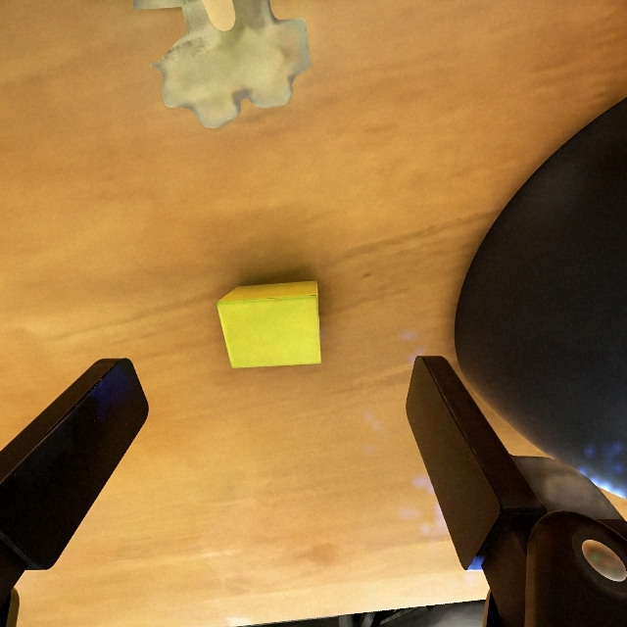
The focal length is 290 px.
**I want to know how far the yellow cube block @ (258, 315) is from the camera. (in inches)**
roughly 3.8 inches

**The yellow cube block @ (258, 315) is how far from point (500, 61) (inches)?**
roughly 4.3 inches

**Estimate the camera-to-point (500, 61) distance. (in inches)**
roughly 3.5 inches

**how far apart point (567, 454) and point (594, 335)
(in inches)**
roughly 2.0 inches

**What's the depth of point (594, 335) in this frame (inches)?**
roughly 3.1 inches

